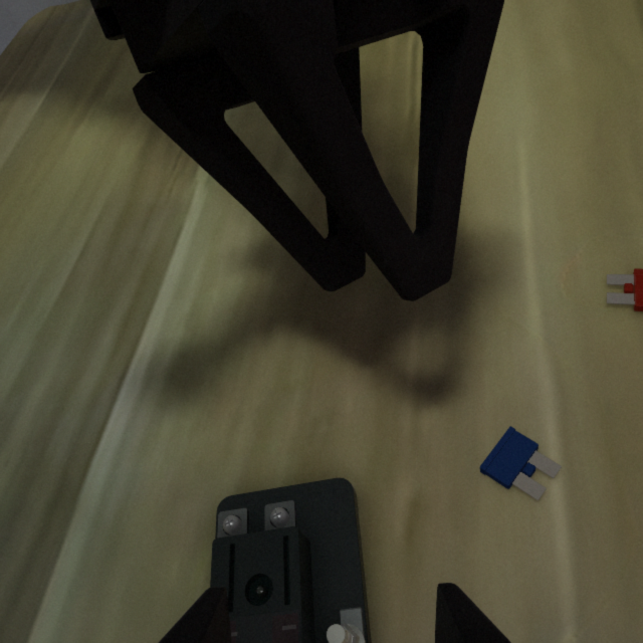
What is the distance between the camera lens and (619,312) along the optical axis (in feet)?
0.695

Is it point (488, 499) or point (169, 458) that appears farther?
point (169, 458)

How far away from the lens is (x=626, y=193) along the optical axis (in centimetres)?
24.2

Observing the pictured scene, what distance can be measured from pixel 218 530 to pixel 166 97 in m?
0.134

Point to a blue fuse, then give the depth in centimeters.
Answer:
(512,450), 18.9 centimeters

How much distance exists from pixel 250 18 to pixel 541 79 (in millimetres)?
245

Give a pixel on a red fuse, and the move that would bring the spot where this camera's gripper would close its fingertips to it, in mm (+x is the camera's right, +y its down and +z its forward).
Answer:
[636,291], offset (110, -62, 107)

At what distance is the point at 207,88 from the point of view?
0.157m

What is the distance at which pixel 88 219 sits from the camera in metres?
0.332

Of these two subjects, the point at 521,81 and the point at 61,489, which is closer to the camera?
the point at 61,489

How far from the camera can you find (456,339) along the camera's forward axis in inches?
8.79

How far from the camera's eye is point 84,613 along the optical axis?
19.9cm

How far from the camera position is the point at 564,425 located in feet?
0.635

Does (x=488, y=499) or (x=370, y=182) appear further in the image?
(x=488, y=499)

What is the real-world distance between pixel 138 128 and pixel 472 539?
318 mm

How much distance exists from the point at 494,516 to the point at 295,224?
0.108 metres

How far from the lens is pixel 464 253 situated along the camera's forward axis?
0.808ft

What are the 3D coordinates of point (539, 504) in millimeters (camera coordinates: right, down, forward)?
(67, 56, 181)

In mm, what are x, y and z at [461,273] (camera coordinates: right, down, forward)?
(57, -19, 241)
